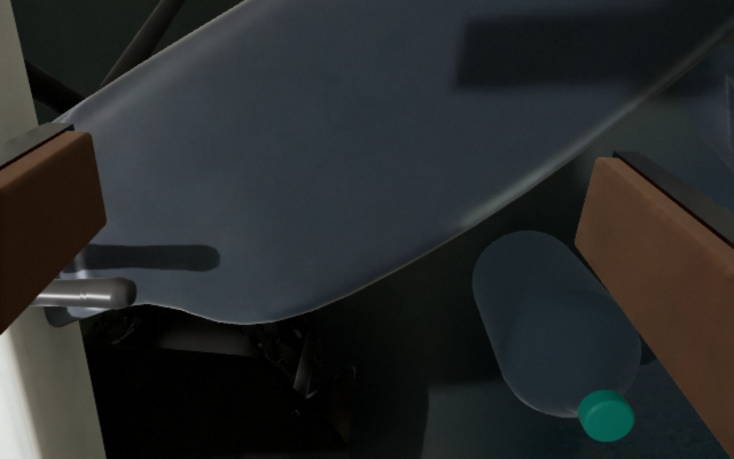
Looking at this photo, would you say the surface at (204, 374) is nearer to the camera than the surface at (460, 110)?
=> Nope
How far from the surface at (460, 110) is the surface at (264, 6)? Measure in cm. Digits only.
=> 6.3
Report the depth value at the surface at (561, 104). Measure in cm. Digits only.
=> 15.8
